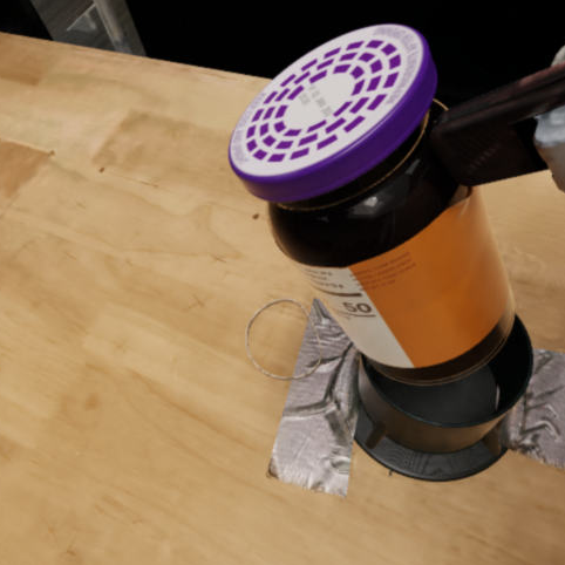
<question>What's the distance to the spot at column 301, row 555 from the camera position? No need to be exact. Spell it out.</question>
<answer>ten inches</answer>
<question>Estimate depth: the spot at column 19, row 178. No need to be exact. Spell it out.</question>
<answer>eighteen inches</answer>
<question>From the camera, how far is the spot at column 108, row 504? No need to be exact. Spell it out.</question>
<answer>eleven inches</answer>
